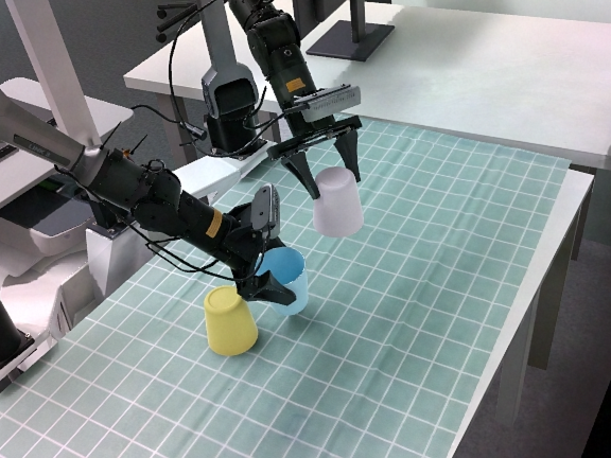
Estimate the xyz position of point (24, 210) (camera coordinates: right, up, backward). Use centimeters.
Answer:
(-53.7, 3.5, -126.1)

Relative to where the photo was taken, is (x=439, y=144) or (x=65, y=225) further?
(x=439, y=144)

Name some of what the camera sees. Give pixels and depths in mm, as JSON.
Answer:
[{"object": "monitor", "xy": [356, 36], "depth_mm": 1690}, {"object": "yellow cup", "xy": [225, 320], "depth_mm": 920}, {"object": "pink cup", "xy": [344, 203], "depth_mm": 918}]

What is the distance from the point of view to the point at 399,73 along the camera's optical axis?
157.6 centimetres

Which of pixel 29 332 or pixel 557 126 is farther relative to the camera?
pixel 557 126

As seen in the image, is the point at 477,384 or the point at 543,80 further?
the point at 543,80

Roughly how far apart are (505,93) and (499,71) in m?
0.107

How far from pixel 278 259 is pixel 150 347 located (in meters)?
0.235

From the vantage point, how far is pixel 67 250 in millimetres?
1271

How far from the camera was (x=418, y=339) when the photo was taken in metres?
0.946

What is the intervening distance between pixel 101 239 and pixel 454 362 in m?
0.653

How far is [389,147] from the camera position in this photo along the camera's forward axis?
1.334 m

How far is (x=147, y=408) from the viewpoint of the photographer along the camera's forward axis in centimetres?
90.3

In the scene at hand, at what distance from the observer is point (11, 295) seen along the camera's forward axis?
1136 mm

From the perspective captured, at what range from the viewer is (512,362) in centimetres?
147.8

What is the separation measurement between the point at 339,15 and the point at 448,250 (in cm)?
104.7

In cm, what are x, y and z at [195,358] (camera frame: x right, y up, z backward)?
(-16.1, -19.0, -96.1)

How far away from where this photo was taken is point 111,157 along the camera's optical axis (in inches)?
30.67
